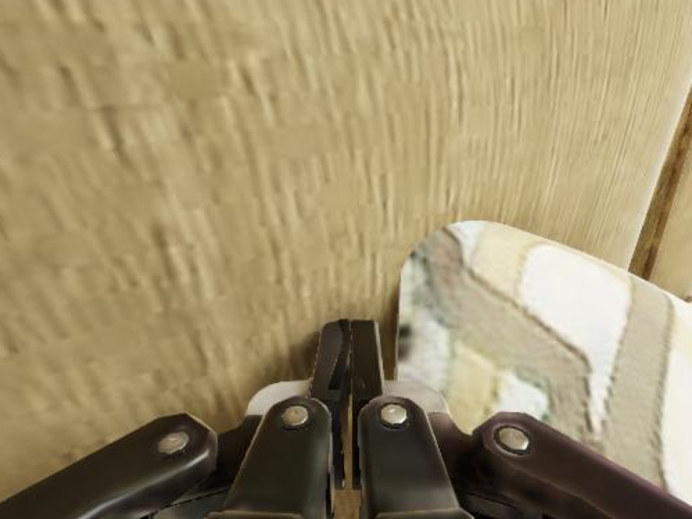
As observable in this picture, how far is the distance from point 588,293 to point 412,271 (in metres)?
0.063

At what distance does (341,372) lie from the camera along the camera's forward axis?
0.276ft

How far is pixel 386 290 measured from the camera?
0.372 ft

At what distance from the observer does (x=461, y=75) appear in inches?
3.86

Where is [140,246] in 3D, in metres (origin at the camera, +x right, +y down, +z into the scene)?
(-0.038, -0.002, 0.076)

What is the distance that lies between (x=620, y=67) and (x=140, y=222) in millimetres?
159

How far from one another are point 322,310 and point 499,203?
66mm

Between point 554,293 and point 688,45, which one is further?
point 688,45

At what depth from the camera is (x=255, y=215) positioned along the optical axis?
0.084 m

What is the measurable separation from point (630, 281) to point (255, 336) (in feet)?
0.448

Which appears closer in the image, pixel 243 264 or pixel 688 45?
pixel 243 264

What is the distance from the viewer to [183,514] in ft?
0.195

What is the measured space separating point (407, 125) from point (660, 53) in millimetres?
126

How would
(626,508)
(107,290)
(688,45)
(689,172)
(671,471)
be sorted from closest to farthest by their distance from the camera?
1. (626,508)
2. (107,290)
3. (671,471)
4. (688,45)
5. (689,172)

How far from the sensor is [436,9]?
9.2 cm

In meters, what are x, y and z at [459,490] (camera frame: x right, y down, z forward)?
(0.017, 0.035, 0.059)

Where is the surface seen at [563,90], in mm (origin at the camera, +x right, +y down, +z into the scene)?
(68, -52, 123)

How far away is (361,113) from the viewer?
0.288 feet

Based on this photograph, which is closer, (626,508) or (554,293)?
(626,508)

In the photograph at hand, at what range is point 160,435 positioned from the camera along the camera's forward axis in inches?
2.52

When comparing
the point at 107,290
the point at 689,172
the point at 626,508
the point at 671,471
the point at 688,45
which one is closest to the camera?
the point at 626,508

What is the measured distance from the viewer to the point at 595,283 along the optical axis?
0.431 ft
